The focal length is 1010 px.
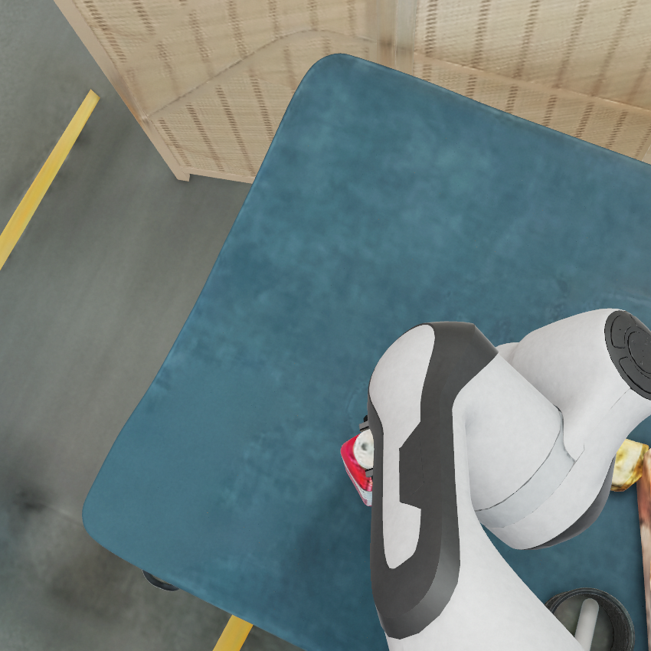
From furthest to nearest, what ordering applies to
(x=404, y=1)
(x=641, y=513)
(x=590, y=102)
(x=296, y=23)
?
1. (x=590, y=102)
2. (x=296, y=23)
3. (x=404, y=1)
4. (x=641, y=513)

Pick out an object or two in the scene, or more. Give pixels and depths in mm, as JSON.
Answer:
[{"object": "clear white tube", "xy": [587, 616], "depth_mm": 1095}]

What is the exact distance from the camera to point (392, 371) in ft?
2.233

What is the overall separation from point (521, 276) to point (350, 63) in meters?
0.365

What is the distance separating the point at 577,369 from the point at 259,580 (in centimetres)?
58.6

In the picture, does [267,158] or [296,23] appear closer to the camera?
[267,158]

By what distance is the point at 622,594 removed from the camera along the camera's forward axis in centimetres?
113.8

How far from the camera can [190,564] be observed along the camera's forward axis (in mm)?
1177

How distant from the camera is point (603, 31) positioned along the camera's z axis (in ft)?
4.670

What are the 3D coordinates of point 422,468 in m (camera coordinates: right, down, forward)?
(0.056, 0.083, 0.594)

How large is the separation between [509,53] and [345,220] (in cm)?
41.1

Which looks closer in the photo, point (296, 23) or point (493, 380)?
point (493, 380)

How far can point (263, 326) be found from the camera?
124.8 centimetres

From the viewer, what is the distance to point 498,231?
1261 mm

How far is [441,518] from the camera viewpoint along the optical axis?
55.5cm

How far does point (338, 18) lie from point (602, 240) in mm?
483

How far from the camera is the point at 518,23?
1.403 meters

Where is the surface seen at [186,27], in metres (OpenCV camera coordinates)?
(-0.205, -0.439, 1.488)
